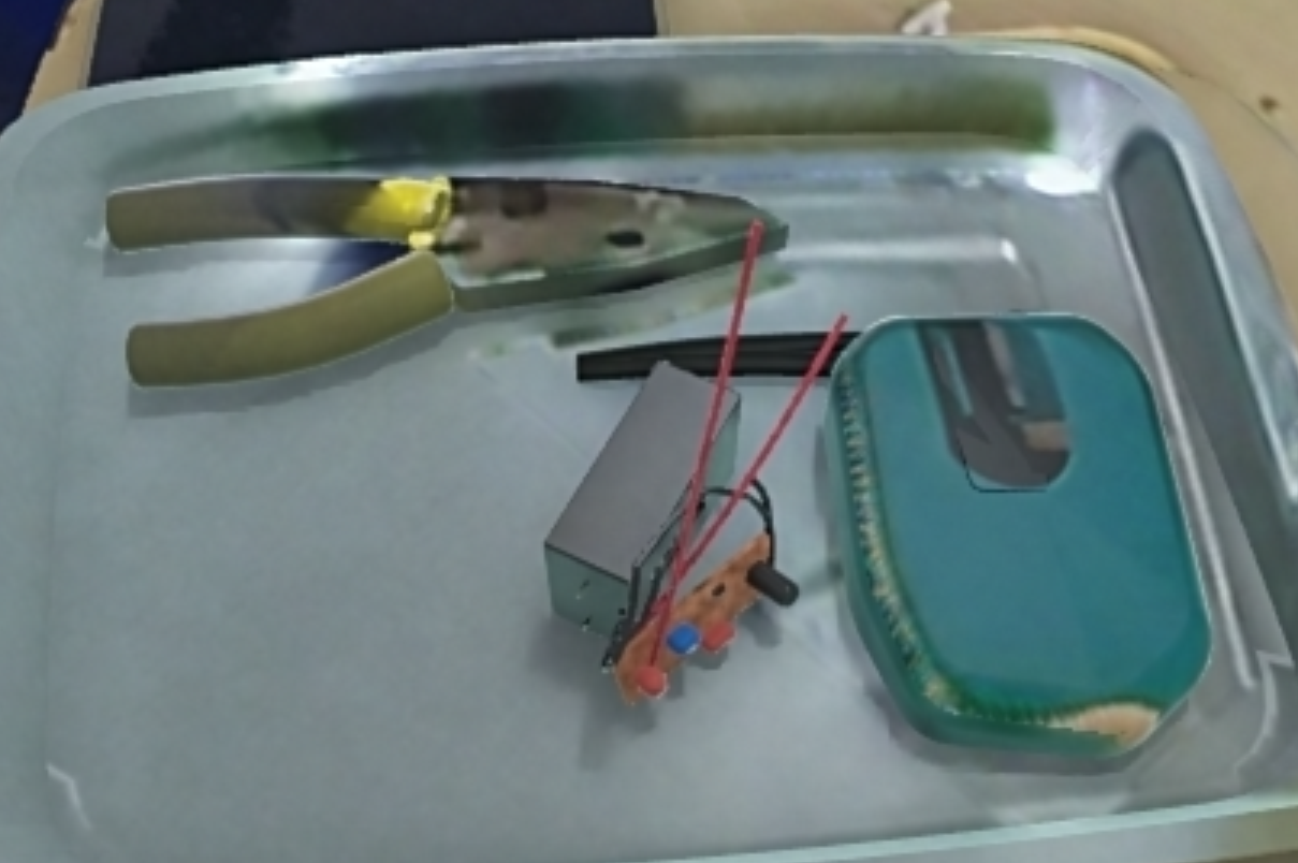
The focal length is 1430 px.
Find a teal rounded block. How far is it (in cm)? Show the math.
Location: (1051, 584)
Endpoints: (840, 559), (1185, 510)
Span in the image = √((1185 − 840)² + (559 − 510)²) = 348 px
Real span ≈ 7.1 cm
Depth = focal length × real span / span in the image = 1430 × 7.1 / 348 = 29.2 cm
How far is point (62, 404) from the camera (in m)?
0.295
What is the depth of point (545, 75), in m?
0.325
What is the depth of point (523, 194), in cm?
31.8
